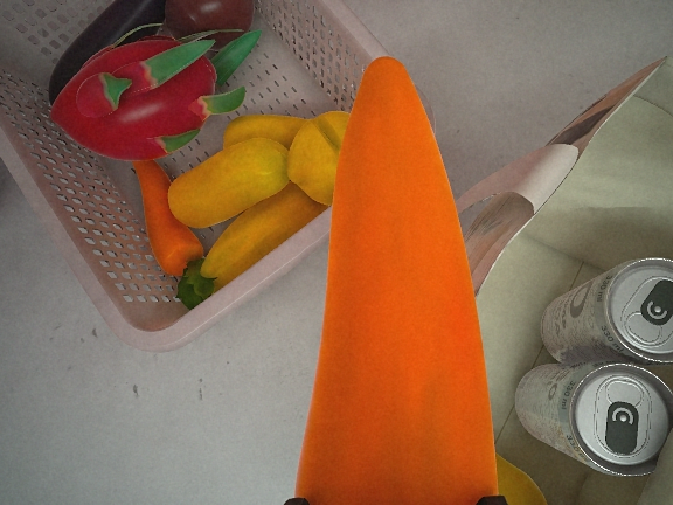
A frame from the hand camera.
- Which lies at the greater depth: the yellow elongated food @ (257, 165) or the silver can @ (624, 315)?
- The yellow elongated food
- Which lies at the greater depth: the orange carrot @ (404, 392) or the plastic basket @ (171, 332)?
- The plastic basket
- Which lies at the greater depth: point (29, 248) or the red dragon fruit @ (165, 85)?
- Point (29, 248)
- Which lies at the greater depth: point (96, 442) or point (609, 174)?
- Point (96, 442)
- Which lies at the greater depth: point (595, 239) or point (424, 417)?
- Point (595, 239)
